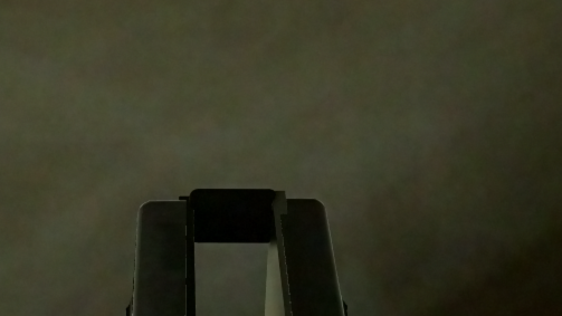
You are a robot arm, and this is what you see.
pixel (291, 283) distance from lens (centimeters)	14
estimated 3D distance, pixel (156, 195) to pixel (186, 108) (centimeters)	2
more remote of pixel (156, 195) and pixel (390, 226)	pixel (390, 226)
